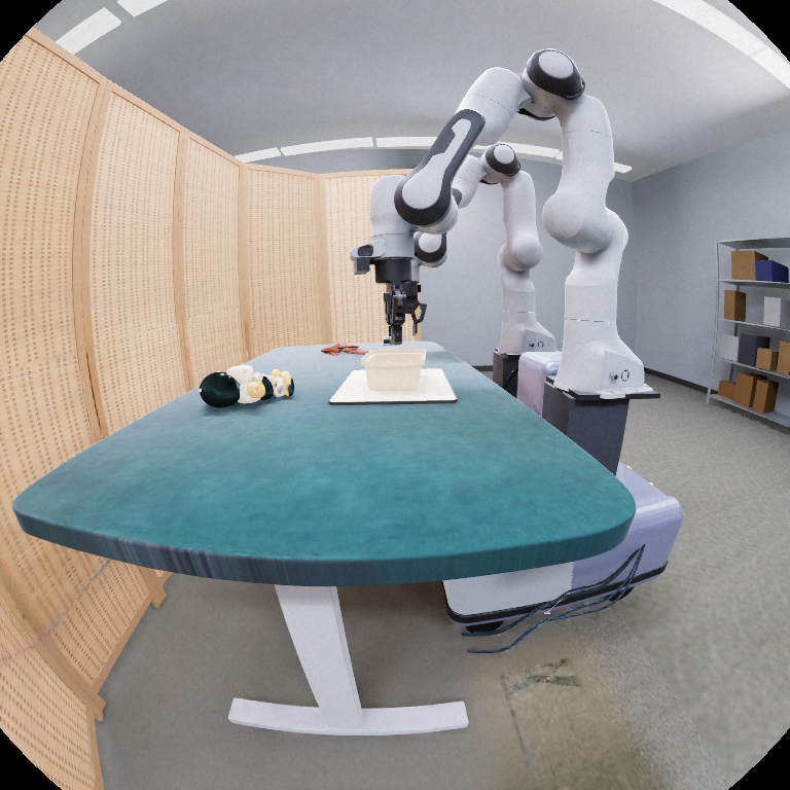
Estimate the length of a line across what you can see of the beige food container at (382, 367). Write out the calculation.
True size ~ 10.2 cm
Opposite edges: (365, 369), (420, 369)
Apparent size = 420 - 365 = 55 px
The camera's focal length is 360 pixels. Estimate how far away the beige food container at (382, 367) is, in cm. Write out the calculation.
Distance from the camera = focal length * true size / apparent size = 360 * 10.2 / 55 = 66.8 cm
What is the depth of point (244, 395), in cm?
57.4
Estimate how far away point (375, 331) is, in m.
2.028
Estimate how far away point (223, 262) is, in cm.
143.8
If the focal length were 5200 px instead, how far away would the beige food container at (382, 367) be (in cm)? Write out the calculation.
Distance from the camera = focal length * true size / apparent size = 5200 * 10.2 / 55 = 964.4 cm
